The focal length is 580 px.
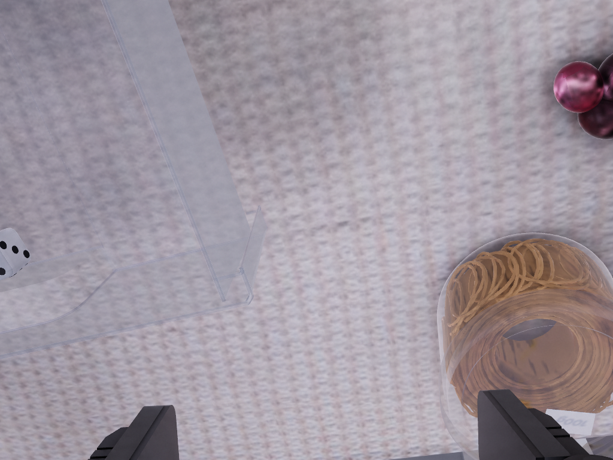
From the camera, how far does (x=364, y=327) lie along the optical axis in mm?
309

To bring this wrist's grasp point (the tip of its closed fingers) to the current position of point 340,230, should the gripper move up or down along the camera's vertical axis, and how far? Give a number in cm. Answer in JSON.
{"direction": "up", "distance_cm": 5.1}

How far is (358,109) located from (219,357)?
15.7 centimetres

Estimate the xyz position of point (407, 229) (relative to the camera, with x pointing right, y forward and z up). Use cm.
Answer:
(4.9, 28.4, 0.0)

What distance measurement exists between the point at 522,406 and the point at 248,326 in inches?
7.94

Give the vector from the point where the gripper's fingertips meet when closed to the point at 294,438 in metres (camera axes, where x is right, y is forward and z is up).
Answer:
(-0.012, 0.196, -0.072)

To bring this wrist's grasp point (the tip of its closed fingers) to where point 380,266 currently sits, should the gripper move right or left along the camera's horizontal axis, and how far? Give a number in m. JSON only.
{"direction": "right", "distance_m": 0.032}

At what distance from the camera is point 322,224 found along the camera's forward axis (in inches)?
11.29

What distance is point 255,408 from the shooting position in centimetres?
33.7

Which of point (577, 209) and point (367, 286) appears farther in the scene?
point (367, 286)

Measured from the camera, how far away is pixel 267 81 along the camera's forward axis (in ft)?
0.855

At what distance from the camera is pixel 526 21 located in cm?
24.2

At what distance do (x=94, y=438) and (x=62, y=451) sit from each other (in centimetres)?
2.6

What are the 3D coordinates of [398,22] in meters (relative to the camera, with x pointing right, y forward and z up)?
(0.039, 0.246, 0.088)

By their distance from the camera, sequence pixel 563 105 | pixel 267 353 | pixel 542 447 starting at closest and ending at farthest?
1. pixel 542 447
2. pixel 563 105
3. pixel 267 353

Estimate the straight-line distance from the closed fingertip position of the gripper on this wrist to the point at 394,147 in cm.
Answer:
15.4

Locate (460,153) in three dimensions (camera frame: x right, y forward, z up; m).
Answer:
(0.070, 0.267, 0.035)

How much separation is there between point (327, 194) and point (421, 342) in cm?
9.7

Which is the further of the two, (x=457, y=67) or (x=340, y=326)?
(x=340, y=326)

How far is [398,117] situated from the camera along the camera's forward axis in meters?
0.262

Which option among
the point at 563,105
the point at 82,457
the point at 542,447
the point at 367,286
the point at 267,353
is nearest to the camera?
the point at 542,447

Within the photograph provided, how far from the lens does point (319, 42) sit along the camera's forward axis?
252 millimetres

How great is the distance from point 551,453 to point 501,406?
0.072 feet

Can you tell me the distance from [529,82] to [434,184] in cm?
6.0

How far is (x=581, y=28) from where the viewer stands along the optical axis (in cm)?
24.1

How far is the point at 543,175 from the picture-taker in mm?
267
